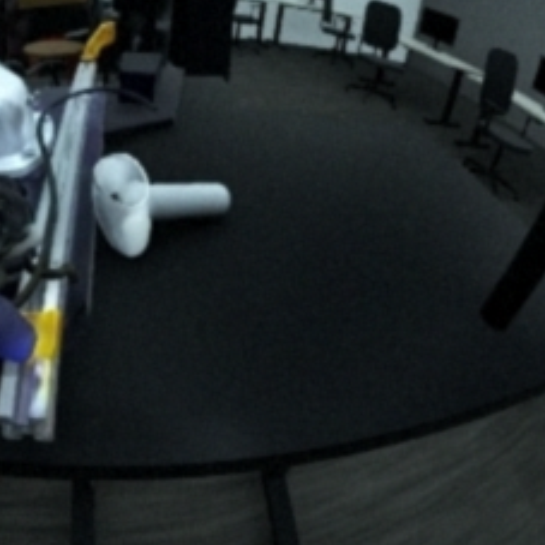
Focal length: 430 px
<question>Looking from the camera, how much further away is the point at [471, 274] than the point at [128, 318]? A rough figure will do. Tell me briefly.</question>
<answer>The point at [471, 274] is 14 cm farther back.</answer>
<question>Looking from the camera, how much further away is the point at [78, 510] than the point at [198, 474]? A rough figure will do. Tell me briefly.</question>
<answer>The point at [78, 510] is 65 cm farther back.</answer>
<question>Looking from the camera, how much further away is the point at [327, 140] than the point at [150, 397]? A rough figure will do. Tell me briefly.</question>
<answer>The point at [327, 140] is 36 cm farther back.</answer>
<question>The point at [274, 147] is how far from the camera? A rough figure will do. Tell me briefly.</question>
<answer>It's 54 cm away.</answer>
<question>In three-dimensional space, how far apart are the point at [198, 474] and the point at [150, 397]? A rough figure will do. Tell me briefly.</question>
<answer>6 cm or so.</answer>
